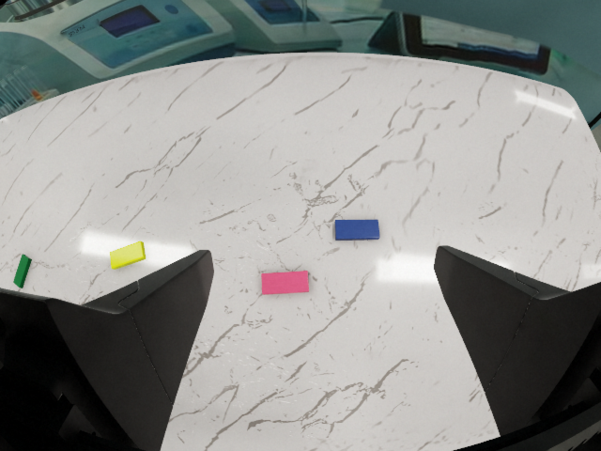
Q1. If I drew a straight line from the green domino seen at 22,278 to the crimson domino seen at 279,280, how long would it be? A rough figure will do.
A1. Approximately 14 inches.

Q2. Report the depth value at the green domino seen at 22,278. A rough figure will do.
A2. Approximately 11 inches.

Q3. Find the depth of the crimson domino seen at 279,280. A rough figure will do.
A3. Approximately 11 inches.

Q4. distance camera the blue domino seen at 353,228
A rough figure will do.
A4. Approximately 11 inches.

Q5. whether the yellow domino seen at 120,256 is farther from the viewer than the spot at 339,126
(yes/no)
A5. No.

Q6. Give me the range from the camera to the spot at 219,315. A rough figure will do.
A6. Approximately 11 inches.

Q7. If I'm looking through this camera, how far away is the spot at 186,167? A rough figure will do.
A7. Approximately 13 inches.

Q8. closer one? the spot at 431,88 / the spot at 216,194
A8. The spot at 216,194.

